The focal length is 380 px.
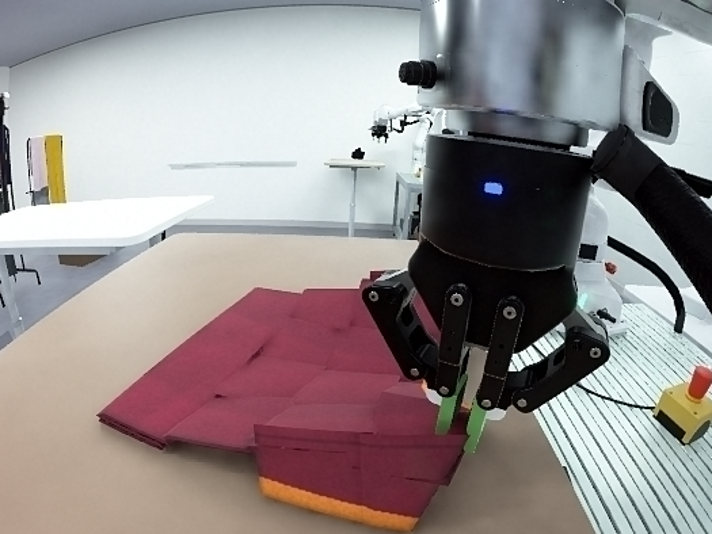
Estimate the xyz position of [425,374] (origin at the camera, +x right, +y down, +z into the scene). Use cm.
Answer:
(3.7, 5.8, 19.7)

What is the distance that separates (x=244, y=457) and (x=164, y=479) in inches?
2.43

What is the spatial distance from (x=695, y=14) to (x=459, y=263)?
0.15m

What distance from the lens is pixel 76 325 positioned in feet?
1.30

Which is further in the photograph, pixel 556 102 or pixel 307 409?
pixel 307 409

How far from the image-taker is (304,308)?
1.479 ft

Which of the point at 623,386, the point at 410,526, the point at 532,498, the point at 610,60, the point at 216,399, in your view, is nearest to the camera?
the point at 610,60

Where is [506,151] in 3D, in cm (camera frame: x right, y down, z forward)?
(5.1, -4.0, 11.9)

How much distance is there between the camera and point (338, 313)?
0.43 metres

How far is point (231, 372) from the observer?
322mm

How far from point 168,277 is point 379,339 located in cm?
38.0

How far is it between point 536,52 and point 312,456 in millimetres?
216

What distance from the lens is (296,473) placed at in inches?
7.85

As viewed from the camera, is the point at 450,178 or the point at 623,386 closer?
the point at 450,178

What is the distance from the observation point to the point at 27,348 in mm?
331

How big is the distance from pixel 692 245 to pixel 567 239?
0.05m

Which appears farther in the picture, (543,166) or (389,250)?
(389,250)

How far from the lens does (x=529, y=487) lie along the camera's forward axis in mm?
215

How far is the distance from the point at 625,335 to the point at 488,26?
79.9cm

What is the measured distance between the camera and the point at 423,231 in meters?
0.16

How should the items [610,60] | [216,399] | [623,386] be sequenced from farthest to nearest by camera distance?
[623,386]
[216,399]
[610,60]

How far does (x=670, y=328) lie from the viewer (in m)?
0.68

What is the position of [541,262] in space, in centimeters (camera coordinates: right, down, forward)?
(7.0, -0.2, 13.2)
